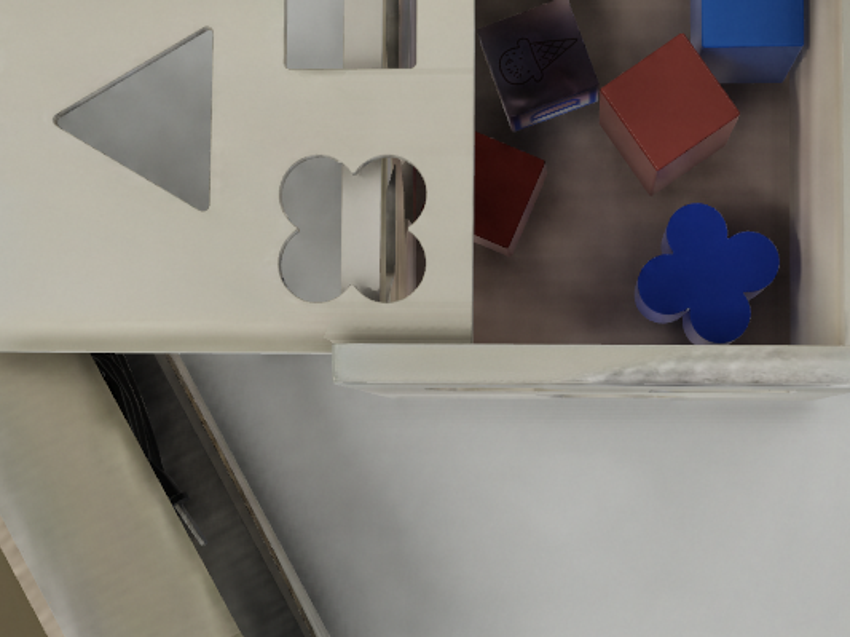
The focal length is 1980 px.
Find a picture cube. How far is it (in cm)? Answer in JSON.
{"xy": [522, 63], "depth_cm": 60.5}
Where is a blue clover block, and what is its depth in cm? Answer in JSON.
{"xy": [689, 273], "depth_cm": 58.6}
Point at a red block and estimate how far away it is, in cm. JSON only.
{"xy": [667, 106], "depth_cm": 57.0}
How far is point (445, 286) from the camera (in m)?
0.514
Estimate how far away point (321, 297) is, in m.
0.648
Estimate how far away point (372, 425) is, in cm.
64.4
